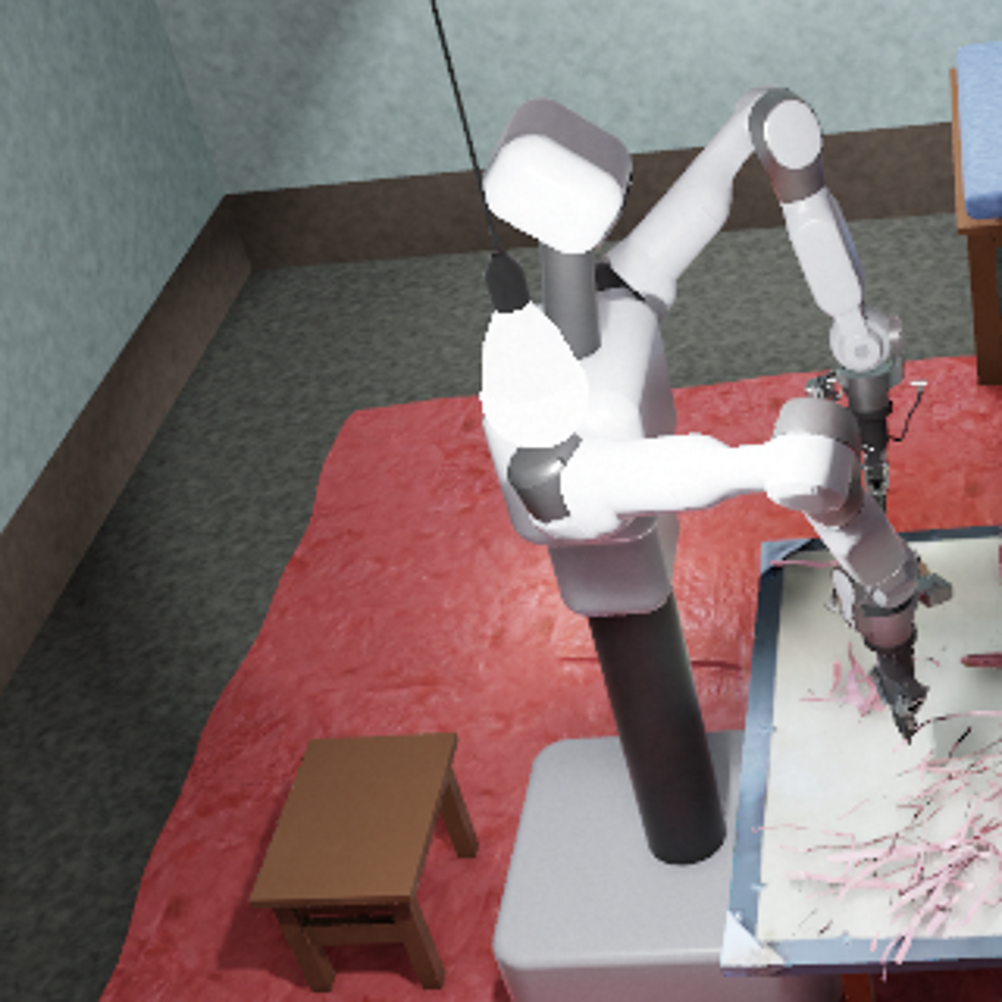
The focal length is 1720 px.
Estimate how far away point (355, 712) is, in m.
3.481
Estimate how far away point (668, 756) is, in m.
2.554
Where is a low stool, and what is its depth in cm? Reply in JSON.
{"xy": [377, 862], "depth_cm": 278.4}
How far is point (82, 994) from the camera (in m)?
3.001
